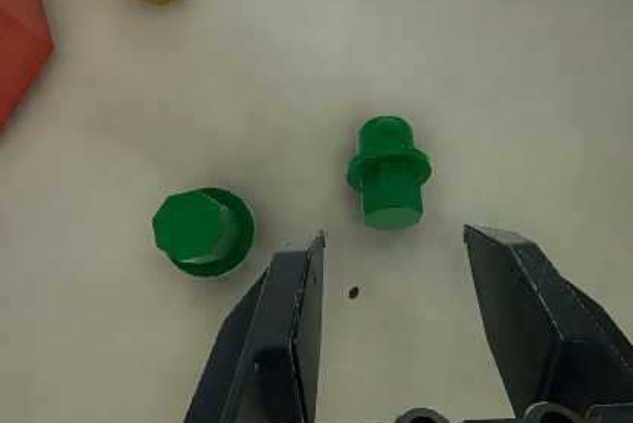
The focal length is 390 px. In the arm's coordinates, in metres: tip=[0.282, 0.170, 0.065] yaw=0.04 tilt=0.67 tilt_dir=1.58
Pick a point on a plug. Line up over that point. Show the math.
Plug: at (397, 167)
Spot straight below the gripper: (395, 225)
Error right in the picture: about 0.001 m
Error up in the picture: about 0.015 m
Picture right, in the arm's axes = (cos(yaw), sin(yaw)) = (cos(0.04), sin(0.04)) = (0.999, 0.040)
Picture up, in the arm's axes = (-sin(yaw), cos(yaw)) = (-0.040, 0.999)
Move = error right * picture right + error up * picture up = 0.001 * (0.999, 0.040) + 0.015 * (-0.040, 0.999) = (0.000, 0.015) m
Goal = tip + move = (0.282, 0.170) + (0.000, 0.015) = (0.282, 0.185) m
Length of the move = sqrt(0.000^2 + 0.015^2) = 0.015 m
Lined up before moving (within 0.02 m)? 0.015 < 0.02, so yes
